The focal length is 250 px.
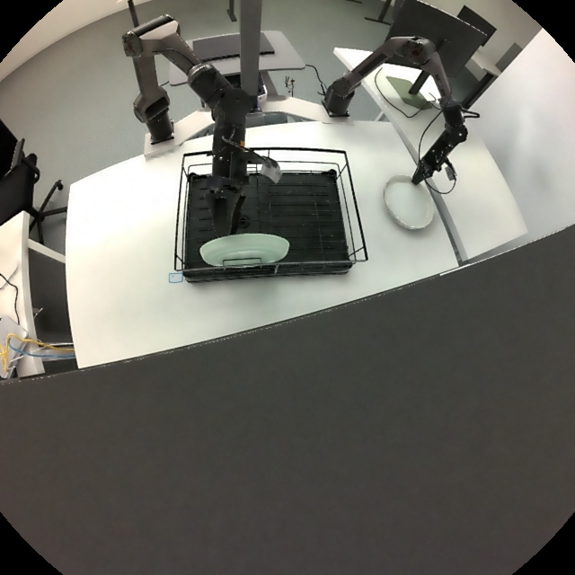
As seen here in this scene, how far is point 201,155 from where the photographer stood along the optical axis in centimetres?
64.6

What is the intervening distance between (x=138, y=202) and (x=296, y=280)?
19.54 inches

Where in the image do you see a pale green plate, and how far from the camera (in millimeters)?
(222, 250), 429 millimeters

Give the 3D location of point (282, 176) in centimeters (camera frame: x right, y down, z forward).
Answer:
(-1.4, -30.6, 64.8)

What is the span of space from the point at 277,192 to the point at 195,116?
491 millimetres

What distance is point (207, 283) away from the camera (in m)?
0.587

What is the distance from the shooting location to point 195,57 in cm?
28.2

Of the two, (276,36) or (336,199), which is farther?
(276,36)

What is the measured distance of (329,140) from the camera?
70.9 cm

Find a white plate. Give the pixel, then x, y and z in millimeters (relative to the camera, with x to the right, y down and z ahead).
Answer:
[412,199], at (396, -277, 693)

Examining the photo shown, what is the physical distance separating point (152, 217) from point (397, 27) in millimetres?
1058

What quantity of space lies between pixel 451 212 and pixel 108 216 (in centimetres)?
110.7

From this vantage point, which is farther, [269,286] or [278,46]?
[278,46]

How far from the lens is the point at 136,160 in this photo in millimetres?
620

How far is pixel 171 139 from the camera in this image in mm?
628

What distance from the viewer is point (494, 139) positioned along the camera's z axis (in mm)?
1008

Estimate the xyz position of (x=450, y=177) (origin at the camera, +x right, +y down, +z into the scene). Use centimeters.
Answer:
(49.0, -33.1, 59.4)

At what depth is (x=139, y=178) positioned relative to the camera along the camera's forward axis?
0.611 m
